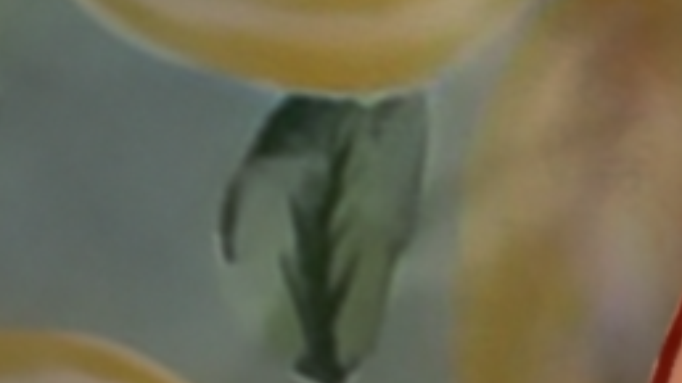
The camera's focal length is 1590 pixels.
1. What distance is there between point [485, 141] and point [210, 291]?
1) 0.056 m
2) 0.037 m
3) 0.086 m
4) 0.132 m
2
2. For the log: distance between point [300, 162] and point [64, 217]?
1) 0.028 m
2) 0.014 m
1
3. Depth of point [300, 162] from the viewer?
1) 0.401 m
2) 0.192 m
2
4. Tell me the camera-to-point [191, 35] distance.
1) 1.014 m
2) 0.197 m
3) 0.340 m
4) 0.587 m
2
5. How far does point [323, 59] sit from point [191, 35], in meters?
0.016 m
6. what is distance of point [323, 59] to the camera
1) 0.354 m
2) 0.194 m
2
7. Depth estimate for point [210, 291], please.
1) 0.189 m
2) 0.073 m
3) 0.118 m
1
